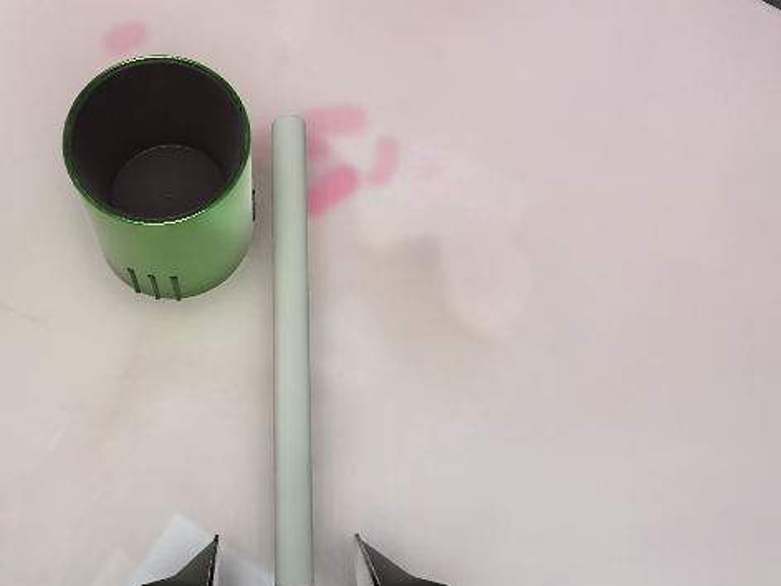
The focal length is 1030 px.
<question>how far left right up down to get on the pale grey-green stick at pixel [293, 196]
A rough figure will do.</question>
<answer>Jog 0 cm right and 6 cm up.</answer>
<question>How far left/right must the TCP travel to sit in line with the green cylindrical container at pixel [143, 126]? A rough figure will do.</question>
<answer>It's 3 cm left.</answer>
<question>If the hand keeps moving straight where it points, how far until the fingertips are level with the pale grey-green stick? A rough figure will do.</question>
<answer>Approximately 5 cm.</answer>
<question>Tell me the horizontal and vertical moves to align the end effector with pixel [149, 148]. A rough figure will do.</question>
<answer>About 3 cm left and 7 cm up.</answer>
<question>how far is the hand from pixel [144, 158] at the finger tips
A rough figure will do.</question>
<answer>Something like 9 cm.</answer>
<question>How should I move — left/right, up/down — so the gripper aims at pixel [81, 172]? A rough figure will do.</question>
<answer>You'd go 4 cm left and 7 cm up.</answer>
